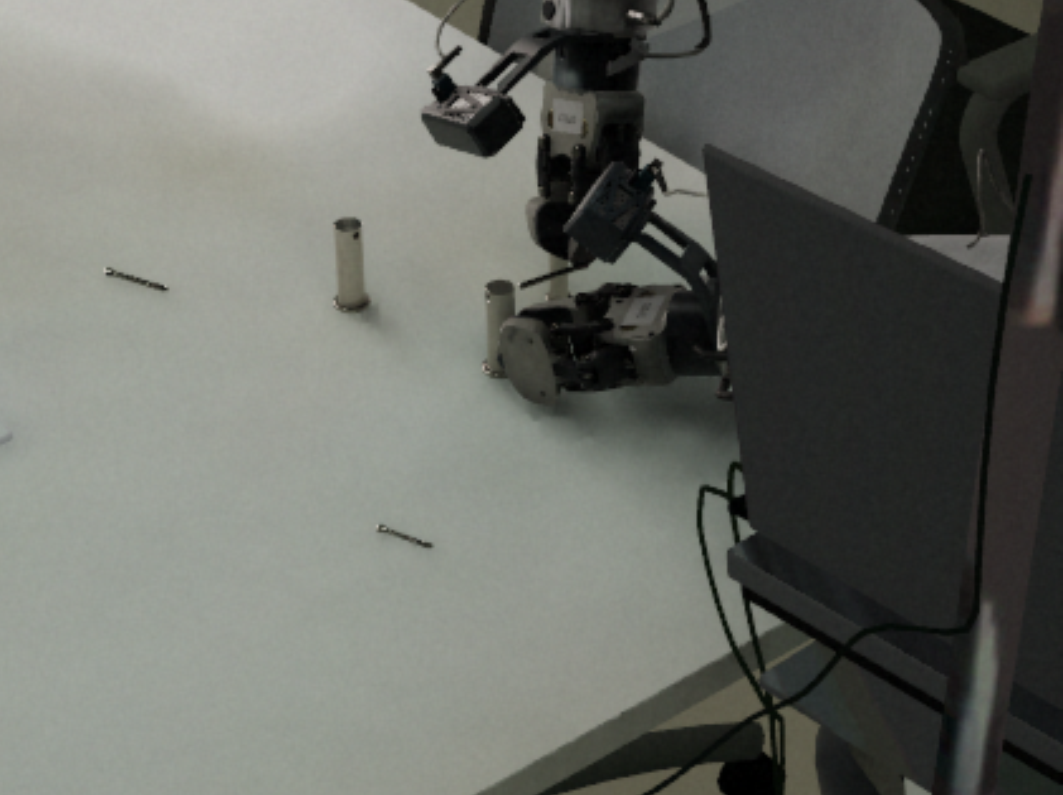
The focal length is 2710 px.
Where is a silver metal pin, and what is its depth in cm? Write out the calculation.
Pixel: (354, 294)
Opposite edges: (352, 217), (352, 312)
Apparent size = 312 - 217 = 95 px
Real size ≈ 6.9 cm
Depth = focal length · real size / apparent size = 2710 · 6.9 / 95 = 196.8 cm
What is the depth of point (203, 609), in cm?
162.0
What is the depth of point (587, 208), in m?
1.668
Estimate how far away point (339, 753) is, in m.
1.512
